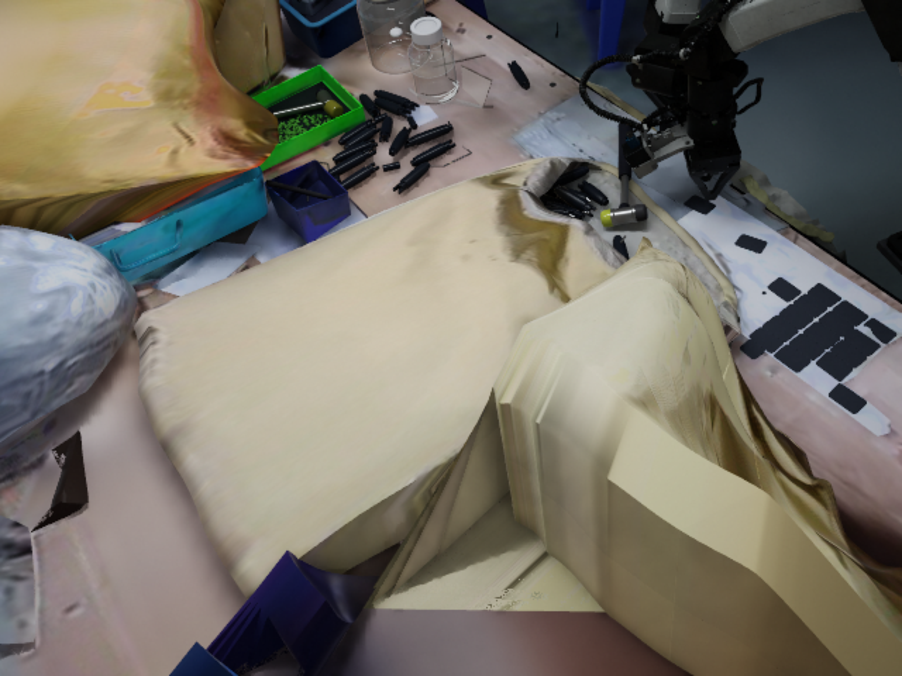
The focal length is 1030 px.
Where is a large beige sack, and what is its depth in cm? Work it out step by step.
Location: (577, 516)
Edge pixels: (634, 634), (705, 287)
Size in the image = √((705 − 634)² + (634 − 287)²) = 354 px
Real size ≈ 37.3 cm
Distance from the camera = focal length × real size / size in the image = 1030 × 37.3 / 354 = 108.5 cm
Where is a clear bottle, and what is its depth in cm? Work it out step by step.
Location: (441, 69)
Edge pixels: (411, 73), (455, 66)
Size in the image = √((455 − 411)² + (73 − 66)²) = 45 px
Real size ≈ 7.0 cm
Distance from the camera = focal length × real size / size in the image = 1030 × 7.0 / 45 = 160.2 cm
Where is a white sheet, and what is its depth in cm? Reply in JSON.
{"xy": [808, 342], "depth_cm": 127.5}
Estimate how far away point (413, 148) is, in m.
1.620
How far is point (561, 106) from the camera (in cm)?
163.6
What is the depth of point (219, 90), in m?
1.434
